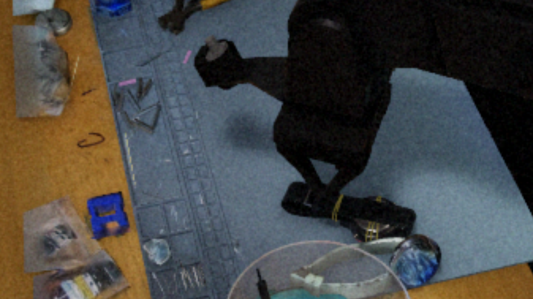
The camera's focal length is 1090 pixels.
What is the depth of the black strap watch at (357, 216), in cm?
94.2
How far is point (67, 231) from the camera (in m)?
0.928
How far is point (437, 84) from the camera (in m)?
1.031
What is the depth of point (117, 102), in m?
1.033
